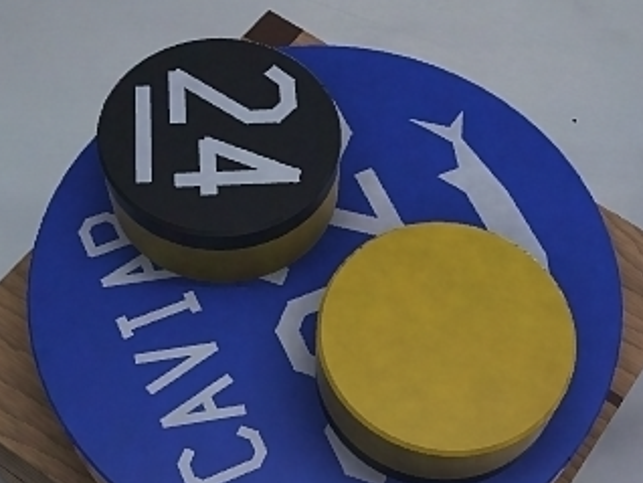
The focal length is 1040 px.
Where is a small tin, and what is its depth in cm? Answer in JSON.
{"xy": [447, 399], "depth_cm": 19.3}
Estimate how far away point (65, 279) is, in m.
0.22
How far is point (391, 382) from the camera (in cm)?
19.3
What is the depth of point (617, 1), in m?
0.42
